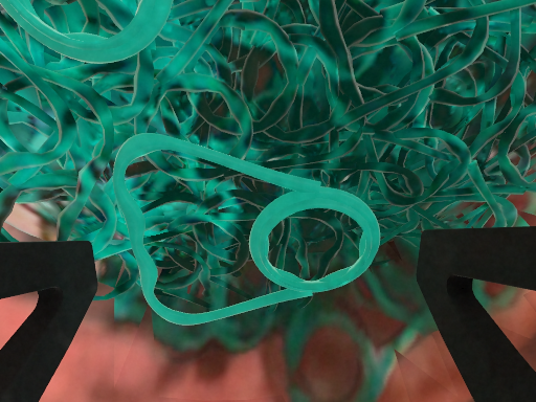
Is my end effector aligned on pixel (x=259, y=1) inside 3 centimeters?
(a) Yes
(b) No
b
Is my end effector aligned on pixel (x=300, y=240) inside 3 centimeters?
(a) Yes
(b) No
a
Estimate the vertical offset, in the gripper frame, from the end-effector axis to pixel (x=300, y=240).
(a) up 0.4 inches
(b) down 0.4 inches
b
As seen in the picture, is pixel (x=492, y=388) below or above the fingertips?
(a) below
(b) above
a
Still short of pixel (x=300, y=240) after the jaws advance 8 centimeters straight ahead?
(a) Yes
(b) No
b
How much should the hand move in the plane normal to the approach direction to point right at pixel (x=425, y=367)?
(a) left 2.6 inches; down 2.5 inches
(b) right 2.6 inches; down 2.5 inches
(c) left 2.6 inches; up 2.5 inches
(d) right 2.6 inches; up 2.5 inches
b
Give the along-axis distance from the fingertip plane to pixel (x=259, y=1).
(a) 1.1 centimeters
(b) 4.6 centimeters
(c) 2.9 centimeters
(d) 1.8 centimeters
c
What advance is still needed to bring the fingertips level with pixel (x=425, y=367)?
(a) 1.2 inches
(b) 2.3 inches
a
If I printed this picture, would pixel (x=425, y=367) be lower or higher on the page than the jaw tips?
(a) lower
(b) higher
a
